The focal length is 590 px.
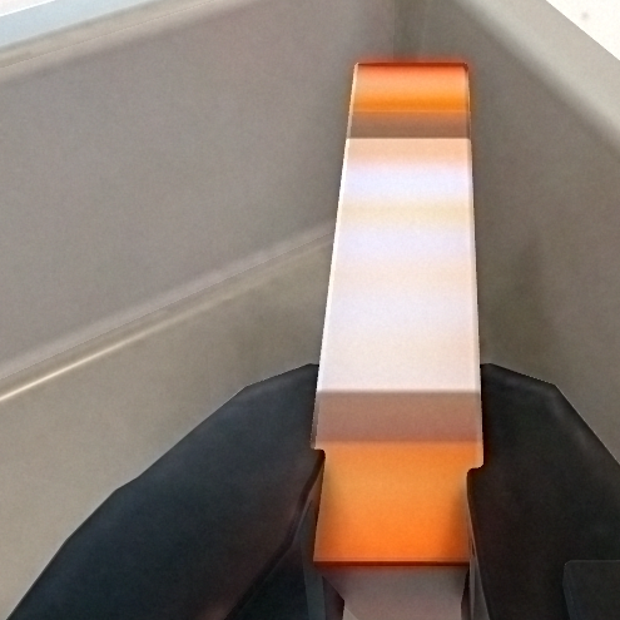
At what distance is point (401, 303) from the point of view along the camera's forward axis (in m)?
0.065

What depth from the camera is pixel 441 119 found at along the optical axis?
82mm

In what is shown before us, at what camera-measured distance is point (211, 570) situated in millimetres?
43

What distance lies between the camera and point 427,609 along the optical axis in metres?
0.074

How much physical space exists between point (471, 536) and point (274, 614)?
1.7 centimetres

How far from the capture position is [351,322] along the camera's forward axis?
0.214ft

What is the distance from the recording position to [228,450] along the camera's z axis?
59mm

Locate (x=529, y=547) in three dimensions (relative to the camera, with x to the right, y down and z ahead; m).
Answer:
(0.017, 0.019, 0.043)

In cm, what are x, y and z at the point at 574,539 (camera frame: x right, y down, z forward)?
(2.1, 1.9, 4.3)

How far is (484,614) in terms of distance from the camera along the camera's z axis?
0.040 meters

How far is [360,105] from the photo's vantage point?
0.086 metres

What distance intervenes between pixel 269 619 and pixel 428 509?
0.056 feet

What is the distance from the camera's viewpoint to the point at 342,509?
0.054m

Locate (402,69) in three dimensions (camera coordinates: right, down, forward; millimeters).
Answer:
(15, -35, 89)
